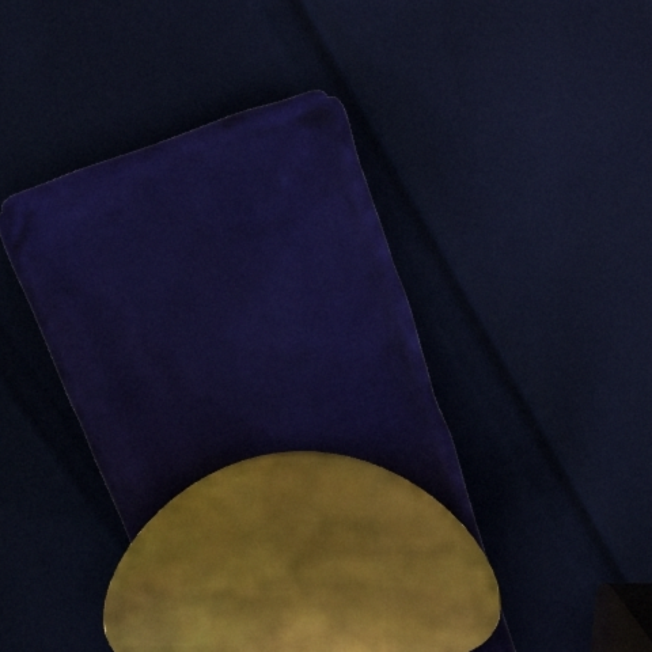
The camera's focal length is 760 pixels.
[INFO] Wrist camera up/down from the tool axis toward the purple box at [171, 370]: up
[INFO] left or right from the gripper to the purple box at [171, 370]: left
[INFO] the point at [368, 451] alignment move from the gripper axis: 0.01 m right and 0.02 m up
